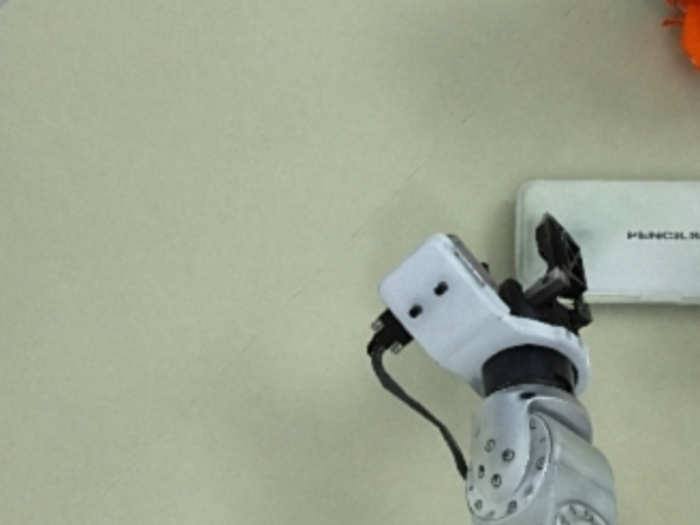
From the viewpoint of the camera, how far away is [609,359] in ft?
1.53

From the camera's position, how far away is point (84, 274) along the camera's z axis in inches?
23.06

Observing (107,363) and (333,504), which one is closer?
(333,504)

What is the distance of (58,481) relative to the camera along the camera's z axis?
1.742ft

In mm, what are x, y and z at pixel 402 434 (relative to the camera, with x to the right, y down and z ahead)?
(38, 123, 484)

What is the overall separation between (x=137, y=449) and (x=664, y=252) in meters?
0.41

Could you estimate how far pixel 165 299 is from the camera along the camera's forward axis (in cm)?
56.2

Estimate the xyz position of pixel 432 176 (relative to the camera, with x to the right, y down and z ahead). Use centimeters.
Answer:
(6.7, -6.8, 54.8)

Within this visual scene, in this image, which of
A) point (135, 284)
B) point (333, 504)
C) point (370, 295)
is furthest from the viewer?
point (135, 284)

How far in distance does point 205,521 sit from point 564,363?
29.4 cm

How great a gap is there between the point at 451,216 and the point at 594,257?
0.12 metres

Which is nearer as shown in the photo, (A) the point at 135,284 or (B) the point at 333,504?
(B) the point at 333,504

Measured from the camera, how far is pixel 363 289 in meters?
0.53

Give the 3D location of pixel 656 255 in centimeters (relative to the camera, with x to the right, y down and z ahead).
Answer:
(21.4, -0.6, 45.5)

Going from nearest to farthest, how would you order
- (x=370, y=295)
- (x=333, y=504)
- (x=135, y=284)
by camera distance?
(x=333, y=504), (x=370, y=295), (x=135, y=284)

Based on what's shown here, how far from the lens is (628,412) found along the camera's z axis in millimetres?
452

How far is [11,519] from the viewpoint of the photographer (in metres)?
0.53

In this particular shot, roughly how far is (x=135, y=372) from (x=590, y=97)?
1.356ft

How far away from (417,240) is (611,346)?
167 millimetres

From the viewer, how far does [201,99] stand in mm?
619

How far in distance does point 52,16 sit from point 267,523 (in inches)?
19.27

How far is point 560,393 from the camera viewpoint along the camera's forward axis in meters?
0.31
